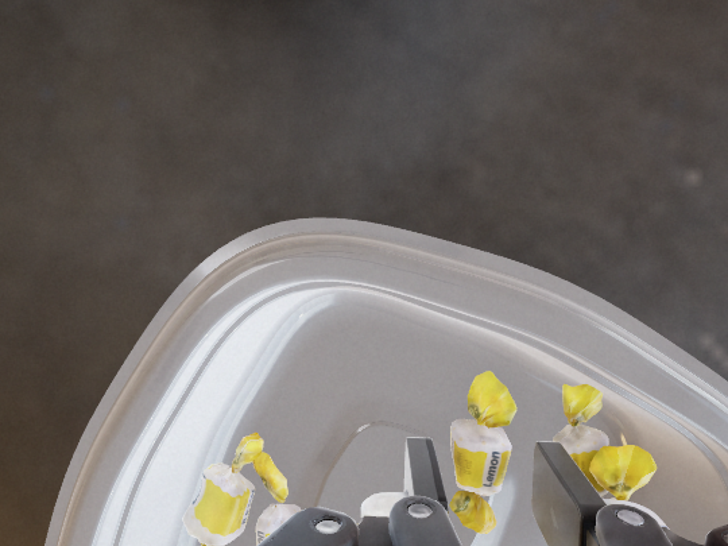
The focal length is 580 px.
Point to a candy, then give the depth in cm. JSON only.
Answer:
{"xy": [223, 525], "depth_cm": 17.6}

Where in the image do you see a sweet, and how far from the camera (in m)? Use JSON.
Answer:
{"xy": [491, 449], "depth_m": 0.177}

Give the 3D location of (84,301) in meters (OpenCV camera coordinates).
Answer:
(-0.091, 0.009, 0.187)

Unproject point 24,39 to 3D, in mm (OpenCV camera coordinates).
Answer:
(-104, -72, 178)

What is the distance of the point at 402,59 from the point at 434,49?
0.010 m

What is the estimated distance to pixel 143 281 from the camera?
0.186 m

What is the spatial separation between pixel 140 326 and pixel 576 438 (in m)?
0.142

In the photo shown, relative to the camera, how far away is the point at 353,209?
0.181 meters

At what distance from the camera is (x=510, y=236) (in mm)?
180

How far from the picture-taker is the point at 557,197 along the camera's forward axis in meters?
0.179

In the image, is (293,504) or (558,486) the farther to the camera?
(293,504)

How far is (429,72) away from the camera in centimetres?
17.5

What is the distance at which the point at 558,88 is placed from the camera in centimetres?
17.5

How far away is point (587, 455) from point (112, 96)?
0.603 feet

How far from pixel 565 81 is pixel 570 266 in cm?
5.6

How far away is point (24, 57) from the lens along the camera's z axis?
0.586ft

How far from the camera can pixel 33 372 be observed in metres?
0.191

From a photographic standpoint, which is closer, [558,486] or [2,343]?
[558,486]
